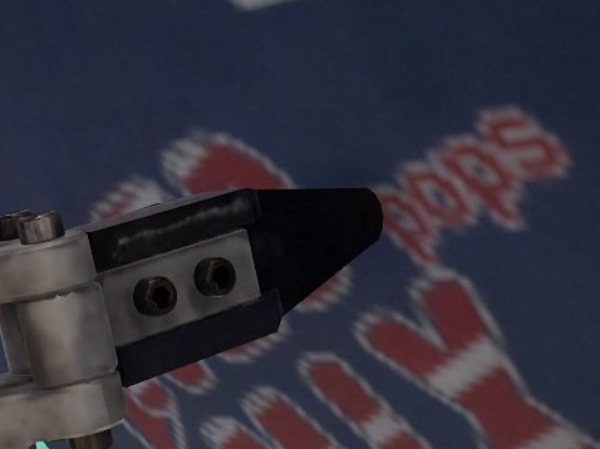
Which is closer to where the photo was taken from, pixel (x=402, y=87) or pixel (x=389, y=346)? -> pixel (x=402, y=87)
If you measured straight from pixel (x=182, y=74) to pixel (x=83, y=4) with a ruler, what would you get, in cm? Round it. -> approximately 2 centimeters
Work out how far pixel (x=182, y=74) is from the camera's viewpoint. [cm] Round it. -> approximately 27 centimeters
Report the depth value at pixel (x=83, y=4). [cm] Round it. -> approximately 28 centimeters
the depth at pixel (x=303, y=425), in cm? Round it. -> approximately 33 centimeters
